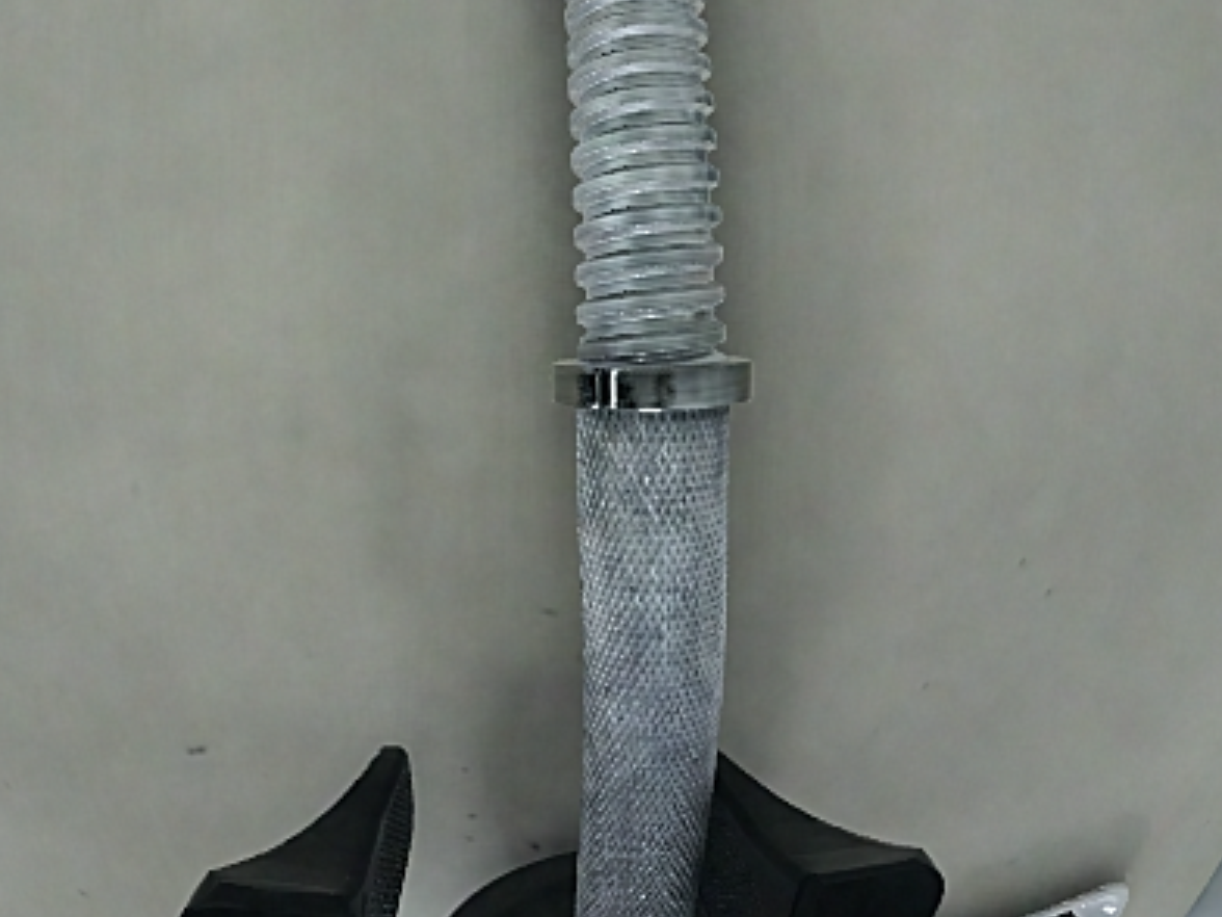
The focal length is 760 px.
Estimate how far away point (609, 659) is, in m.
0.12
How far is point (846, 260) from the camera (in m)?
0.15
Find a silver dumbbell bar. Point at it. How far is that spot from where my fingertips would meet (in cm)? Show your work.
Where the fingertips would meet: pixel (545, 792), depth ~ 14.8 cm
Silver dumbbell bar: pixel (668, 338), depth ~ 11.1 cm
Forward = object depth - fingertip depth = 11.1 - 14.8 = -3.7 cm
Right of the fingertips ~ 1.5 cm
Down from the fingertips ~ -9.7 cm
Straight-line distance = sqrt(forward**2 + right**2 + down**2) = sqrt((-3.7)**2 + 1.5**2 + (-9.7)**2) = 10.5 cm
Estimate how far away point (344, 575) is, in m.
0.16
